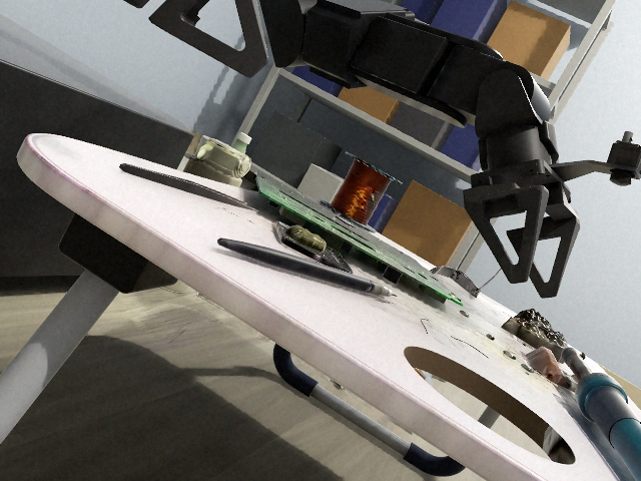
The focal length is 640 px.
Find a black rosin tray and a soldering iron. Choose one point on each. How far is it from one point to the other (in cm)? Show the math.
Black rosin tray: at (307, 249), depth: about 38.6 cm
Soldering iron: at (600, 405), depth: about 33.9 cm
Gap in the image plane: about 17.5 cm
Depth gap = 38.6 - 33.9 = 4.7 cm
Straight-line distance = sqrt(gap in the image plane^2 + depth gap^2) = sqrt(17.5^2 + 4.7^2) = 18.1 cm
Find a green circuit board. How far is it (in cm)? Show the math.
Position in the image: (314, 214)
Edges: (257, 185), (462, 305)
Size in the image = sqrt((462 - 257)^2 + (305 - 185)^2) = 238 px
True size: about 17.1 cm
Depth = focal length * true size / size in the image = 640 * 17.1 / 238 = 46.0 cm
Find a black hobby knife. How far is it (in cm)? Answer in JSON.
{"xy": [352, 281], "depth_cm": 34.5}
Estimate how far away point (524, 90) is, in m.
0.575
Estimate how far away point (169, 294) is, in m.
0.990
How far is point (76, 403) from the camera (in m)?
0.584
